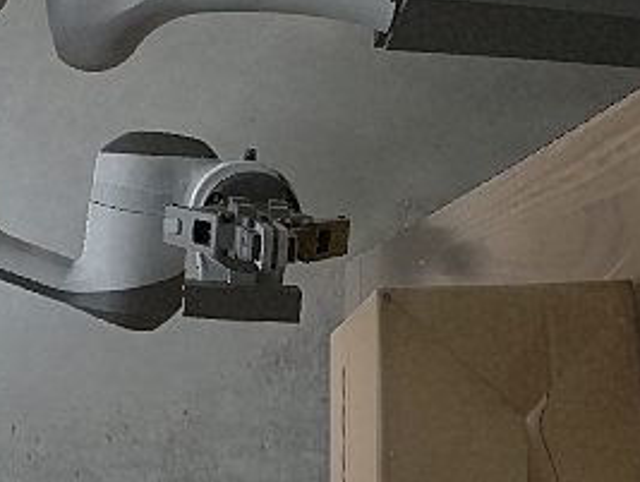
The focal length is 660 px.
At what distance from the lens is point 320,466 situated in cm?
112.6

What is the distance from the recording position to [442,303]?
189 mm

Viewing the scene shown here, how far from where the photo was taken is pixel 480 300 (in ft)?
0.62

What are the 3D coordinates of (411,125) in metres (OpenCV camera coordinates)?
(0.166, -0.209, 1.188)

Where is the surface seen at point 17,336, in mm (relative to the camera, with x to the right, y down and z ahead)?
(-541, 185, 1110)

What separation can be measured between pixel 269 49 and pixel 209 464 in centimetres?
75.3

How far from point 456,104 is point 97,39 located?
0.73 m

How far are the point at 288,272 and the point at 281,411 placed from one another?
243 mm

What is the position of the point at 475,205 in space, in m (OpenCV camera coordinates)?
(0.091, -0.020, 0.383)

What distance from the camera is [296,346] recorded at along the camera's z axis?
114.1 cm

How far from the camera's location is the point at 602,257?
223mm

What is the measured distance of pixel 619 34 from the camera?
2.174 feet

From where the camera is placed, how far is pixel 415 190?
3.865 ft

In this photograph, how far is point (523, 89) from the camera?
120.8 centimetres

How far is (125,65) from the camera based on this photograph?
1164 mm
